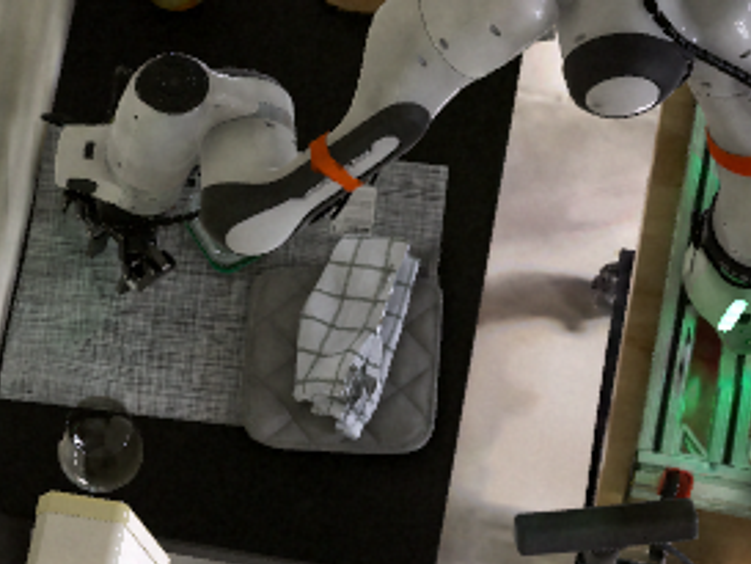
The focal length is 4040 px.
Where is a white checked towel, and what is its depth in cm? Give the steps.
Position in the image: (367, 339)
Opposite edges: (299, 313), (395, 343)
Size in the image = sqrt((395 - 299)^2 + (343 - 313)^2) = 101 px
True size: about 10.8 cm
Distance = focal length * true size / size in the image = 4040 * 10.8 / 101 = 432.0 cm
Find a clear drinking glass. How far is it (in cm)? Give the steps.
Position in the image: (105, 449)
Opposite edges: (100, 396), (100, 492)
Size in the image = 492 - 396 = 96 px
True size: about 10.1 cm
Distance = focal length * true size / size in the image = 4040 * 10.1 / 96 = 425.0 cm
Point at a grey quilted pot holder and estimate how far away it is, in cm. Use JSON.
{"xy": [414, 416], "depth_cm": 431.7}
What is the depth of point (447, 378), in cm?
435.3
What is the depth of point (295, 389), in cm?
430.3
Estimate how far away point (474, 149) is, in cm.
445.2
